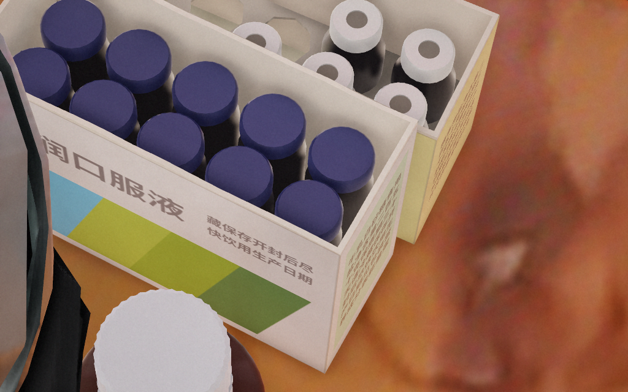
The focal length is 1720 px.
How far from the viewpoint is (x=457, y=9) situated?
43.3cm

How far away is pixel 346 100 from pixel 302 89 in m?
0.013

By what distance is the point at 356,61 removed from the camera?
1.460 ft

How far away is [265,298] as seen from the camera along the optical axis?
1.391 feet

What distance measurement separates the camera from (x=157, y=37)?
0.417 m

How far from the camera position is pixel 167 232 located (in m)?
0.420

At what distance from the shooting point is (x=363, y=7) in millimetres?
441

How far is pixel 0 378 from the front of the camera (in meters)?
0.128

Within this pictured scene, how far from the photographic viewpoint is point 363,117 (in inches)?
15.99

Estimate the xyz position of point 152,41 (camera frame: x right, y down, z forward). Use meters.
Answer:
(-0.039, -0.037, 0.416)

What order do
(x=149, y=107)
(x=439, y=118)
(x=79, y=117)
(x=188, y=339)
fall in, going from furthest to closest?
(x=439, y=118) → (x=149, y=107) → (x=79, y=117) → (x=188, y=339)

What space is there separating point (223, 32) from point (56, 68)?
0.041 meters

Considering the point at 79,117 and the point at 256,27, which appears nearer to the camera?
the point at 79,117

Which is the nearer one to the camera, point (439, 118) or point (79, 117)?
point (79, 117)

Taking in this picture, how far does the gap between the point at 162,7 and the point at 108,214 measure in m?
0.055

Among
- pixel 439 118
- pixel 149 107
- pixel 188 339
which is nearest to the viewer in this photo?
pixel 188 339

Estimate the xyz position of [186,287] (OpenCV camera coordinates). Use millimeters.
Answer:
(-33, 24, 444)

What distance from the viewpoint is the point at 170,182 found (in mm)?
395

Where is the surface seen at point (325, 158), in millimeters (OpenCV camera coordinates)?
(3, -9, 403)

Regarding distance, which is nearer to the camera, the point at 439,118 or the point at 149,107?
the point at 149,107

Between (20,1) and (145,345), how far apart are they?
0.363 ft

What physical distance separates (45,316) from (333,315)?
0.898 feet
